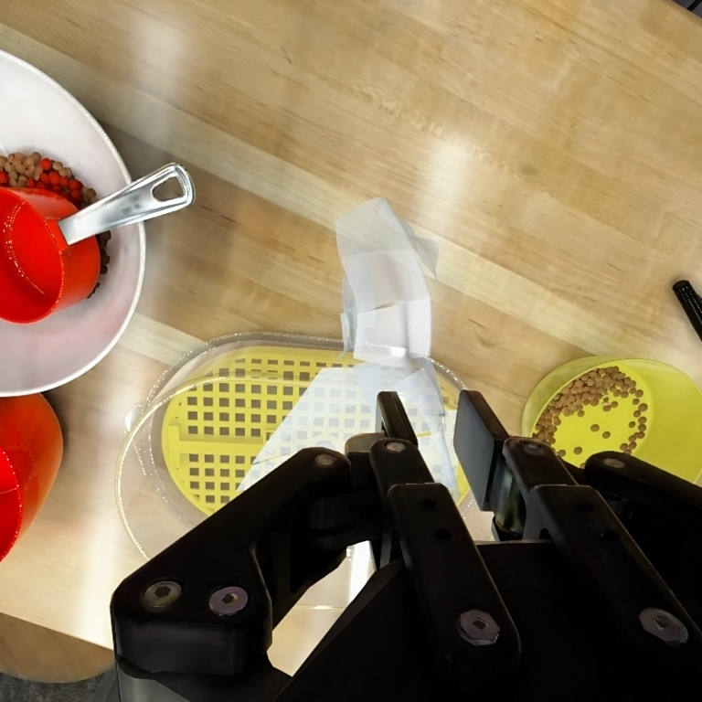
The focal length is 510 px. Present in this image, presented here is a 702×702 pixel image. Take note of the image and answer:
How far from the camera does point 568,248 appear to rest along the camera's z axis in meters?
0.336

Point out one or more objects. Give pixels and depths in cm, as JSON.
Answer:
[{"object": "red measuring cup", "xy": [36, 220], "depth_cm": 29.7}, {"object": "yellow bowl", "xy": [669, 425], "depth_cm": 35.4}, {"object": "small brown balls", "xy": [618, 381], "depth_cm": 35.6}]

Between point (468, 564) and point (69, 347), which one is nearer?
point (468, 564)

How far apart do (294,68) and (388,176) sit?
84mm

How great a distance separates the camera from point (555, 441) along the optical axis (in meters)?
0.371

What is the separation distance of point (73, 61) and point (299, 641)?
0.448 m

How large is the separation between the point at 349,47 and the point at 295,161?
0.236ft

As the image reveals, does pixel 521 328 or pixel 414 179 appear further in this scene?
pixel 521 328

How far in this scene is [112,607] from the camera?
74 millimetres

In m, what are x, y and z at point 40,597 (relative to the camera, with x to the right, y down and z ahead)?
(-0.248, 0.197, 0.406)

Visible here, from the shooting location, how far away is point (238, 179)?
321mm

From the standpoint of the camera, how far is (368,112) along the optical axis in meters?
0.311

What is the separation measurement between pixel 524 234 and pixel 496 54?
0.356 ft

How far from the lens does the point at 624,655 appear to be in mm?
69

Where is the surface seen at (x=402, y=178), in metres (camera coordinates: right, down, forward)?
(0.033, -0.110, 0.322)

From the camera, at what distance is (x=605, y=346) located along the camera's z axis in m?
0.356

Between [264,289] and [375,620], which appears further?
[264,289]

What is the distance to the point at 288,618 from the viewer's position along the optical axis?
416mm
